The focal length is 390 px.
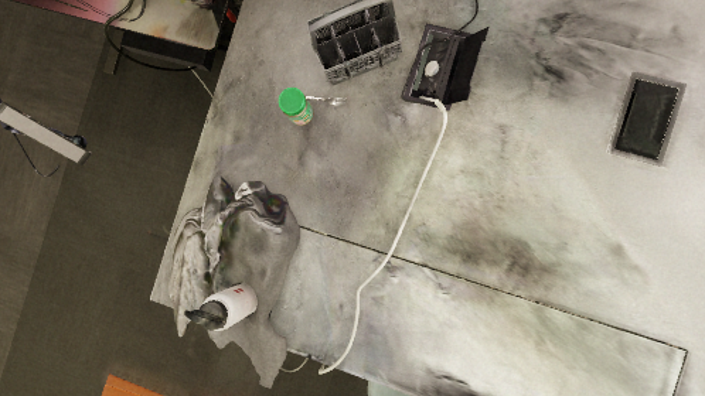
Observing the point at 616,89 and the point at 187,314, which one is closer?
the point at 187,314

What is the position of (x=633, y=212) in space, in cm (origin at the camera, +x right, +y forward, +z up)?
(73.9, 105.2, -4.1)

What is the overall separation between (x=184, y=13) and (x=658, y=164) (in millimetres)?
1474

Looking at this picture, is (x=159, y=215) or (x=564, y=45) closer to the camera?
(x=564, y=45)

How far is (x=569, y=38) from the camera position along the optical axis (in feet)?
3.61

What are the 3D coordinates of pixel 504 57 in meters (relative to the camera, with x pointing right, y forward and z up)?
(0.421, 1.113, 0.391)

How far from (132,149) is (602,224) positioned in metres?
2.31

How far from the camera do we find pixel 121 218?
7.236 ft

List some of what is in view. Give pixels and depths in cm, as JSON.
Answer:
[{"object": "white water bottle", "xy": [241, 301], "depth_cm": 98.0}, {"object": "grey cutlery basket", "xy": [357, 37], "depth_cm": 107.3}, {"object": "grey cloth", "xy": [228, 222], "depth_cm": 107.9}]

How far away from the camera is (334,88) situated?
1152 millimetres

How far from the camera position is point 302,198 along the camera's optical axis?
1137 millimetres

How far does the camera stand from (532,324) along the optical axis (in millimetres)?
1056

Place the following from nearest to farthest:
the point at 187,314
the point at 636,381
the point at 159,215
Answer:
the point at 187,314, the point at 636,381, the point at 159,215

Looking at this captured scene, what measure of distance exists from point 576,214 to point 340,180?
64.9cm

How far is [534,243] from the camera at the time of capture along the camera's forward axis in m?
1.07

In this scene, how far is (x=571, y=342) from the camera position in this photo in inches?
41.10

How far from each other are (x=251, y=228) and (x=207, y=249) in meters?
0.19

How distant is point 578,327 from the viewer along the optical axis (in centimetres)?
104.5
